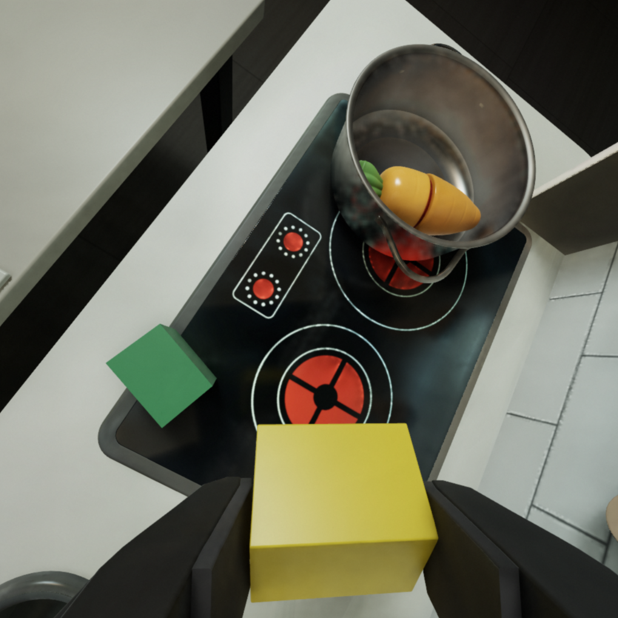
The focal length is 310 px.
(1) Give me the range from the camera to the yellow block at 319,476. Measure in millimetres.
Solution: 72
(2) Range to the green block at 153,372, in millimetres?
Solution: 135
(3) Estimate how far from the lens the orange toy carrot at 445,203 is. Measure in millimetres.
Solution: 184
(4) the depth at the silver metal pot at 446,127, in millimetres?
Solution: 223
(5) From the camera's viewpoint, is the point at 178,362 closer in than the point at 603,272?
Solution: yes
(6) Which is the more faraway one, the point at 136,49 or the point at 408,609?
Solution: point at 136,49
